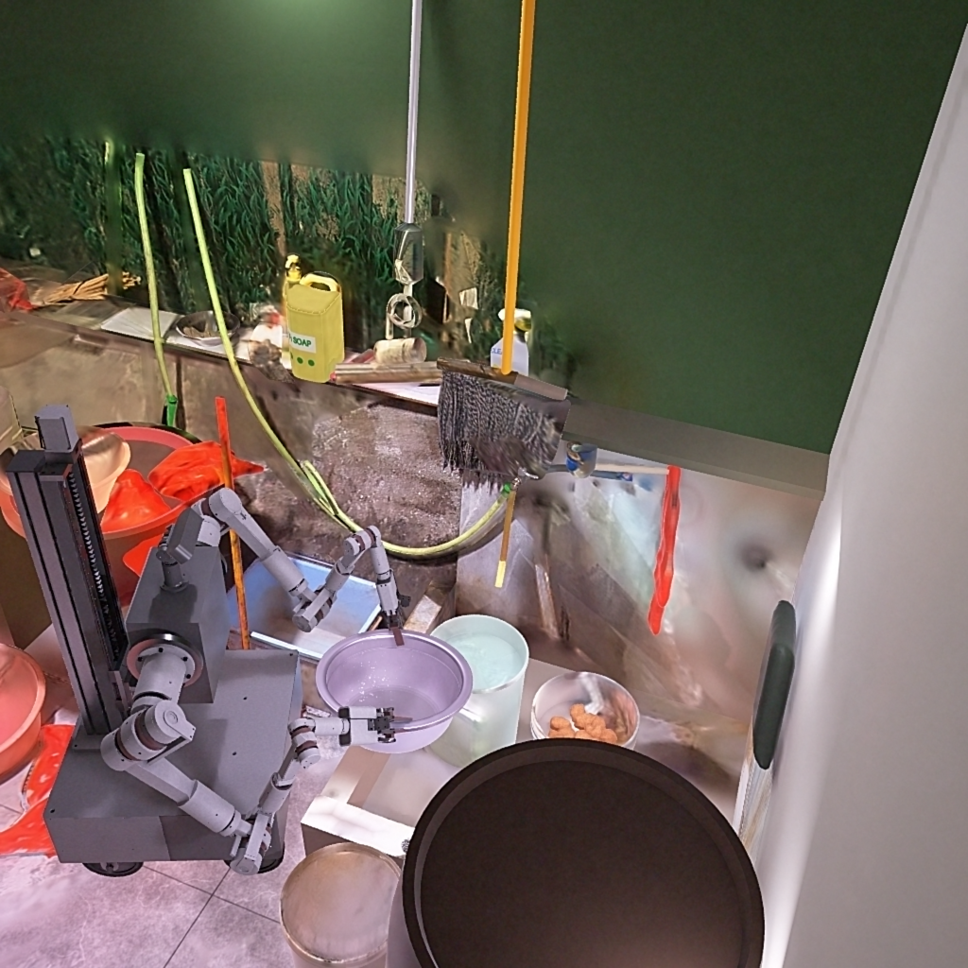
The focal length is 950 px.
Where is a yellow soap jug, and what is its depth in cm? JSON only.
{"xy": [313, 330], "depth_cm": 266.3}
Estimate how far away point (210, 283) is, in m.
2.774
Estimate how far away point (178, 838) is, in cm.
238.6
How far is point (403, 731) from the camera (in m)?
2.260
